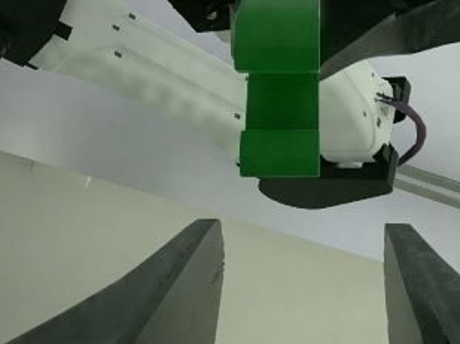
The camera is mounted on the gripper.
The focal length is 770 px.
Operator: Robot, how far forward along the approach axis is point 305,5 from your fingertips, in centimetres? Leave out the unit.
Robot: 3.6
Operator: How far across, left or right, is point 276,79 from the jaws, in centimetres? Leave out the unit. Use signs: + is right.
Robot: -0.3
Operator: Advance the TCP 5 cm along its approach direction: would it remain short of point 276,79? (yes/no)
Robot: no
